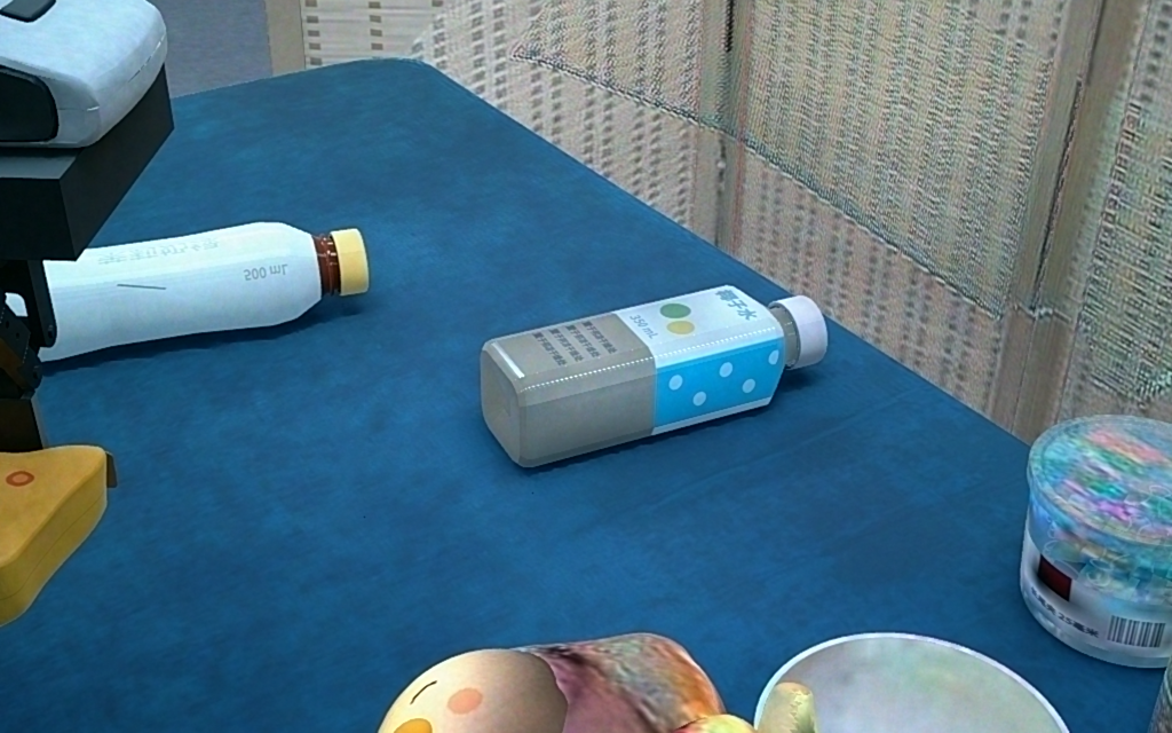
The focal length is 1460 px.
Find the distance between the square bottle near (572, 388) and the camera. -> 0.758 m
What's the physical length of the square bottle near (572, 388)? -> 0.183 m
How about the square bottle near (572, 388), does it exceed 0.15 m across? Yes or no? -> no
